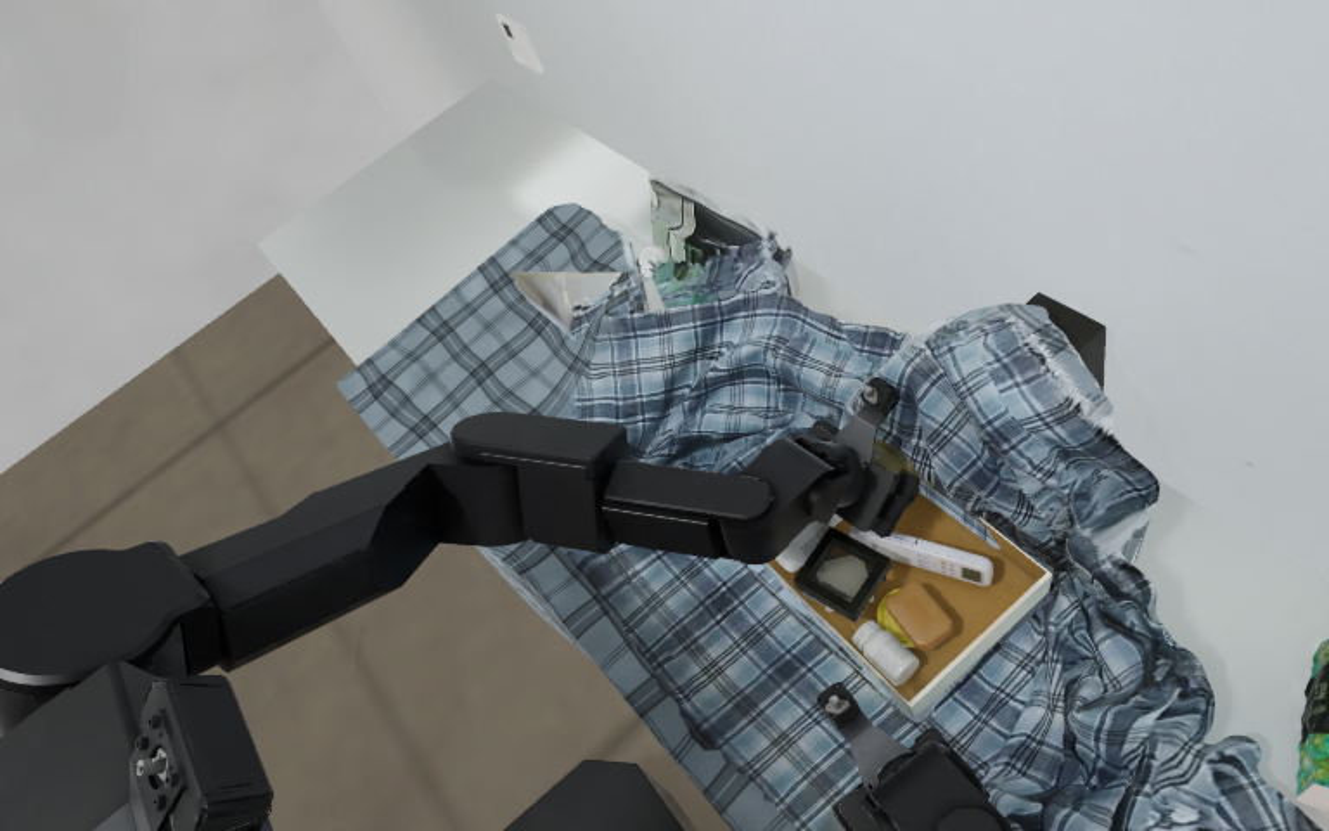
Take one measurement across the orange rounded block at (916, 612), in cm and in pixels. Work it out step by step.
Real size: about 6.2 cm
Edges: (898, 590), (940, 642)
Size in the image = sqrt((940 - 898)^2 + (642 - 590)^2) = 67 px
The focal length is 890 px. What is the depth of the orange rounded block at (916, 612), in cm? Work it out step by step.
Depth = focal length * real size / size in the image = 890 * 6.2 / 67 = 82.4 cm
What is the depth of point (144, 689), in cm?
55.4
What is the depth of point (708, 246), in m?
1.161
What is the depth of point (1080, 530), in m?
0.779
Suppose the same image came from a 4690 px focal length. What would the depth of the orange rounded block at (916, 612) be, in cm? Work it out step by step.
Depth = focal length * real size / size in the image = 4690 * 6.2 / 67 = 434.0 cm
